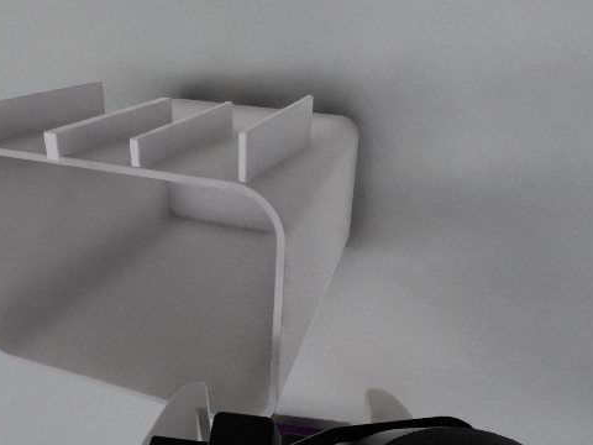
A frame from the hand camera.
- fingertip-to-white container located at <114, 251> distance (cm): 11.5
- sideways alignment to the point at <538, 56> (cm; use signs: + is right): 8.0
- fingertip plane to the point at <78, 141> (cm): 4.0
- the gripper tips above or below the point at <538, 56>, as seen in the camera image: below
